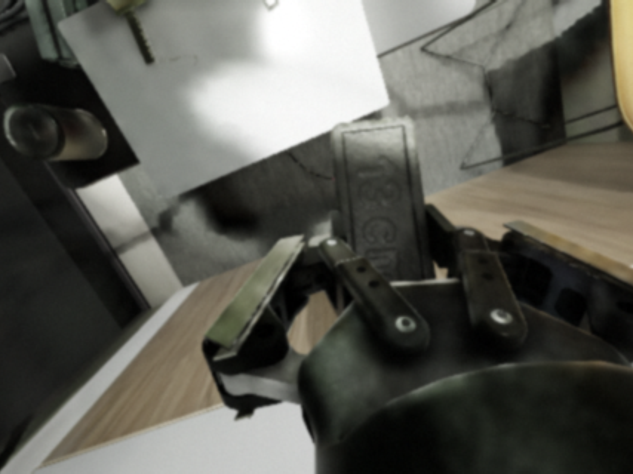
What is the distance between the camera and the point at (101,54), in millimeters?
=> 302 millimeters
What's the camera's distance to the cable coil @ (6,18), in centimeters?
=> 33.0 centimeters
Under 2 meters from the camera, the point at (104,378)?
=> Yes
